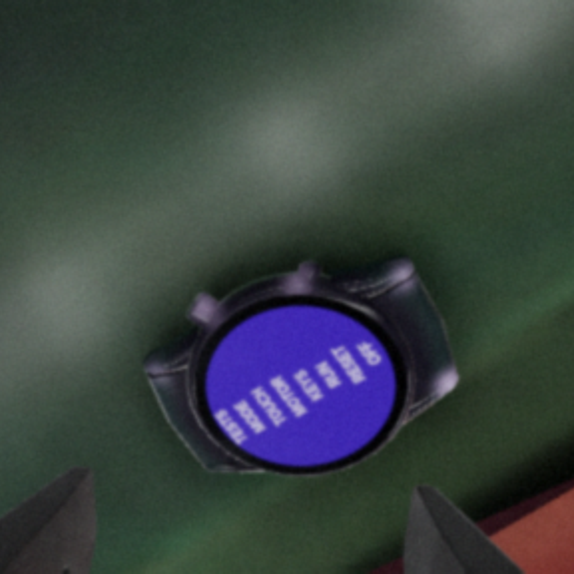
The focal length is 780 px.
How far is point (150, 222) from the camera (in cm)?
14.1
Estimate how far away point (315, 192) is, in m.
0.138
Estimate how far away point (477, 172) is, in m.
0.135
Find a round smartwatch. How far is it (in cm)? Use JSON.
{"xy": [276, 345], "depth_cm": 13.8}
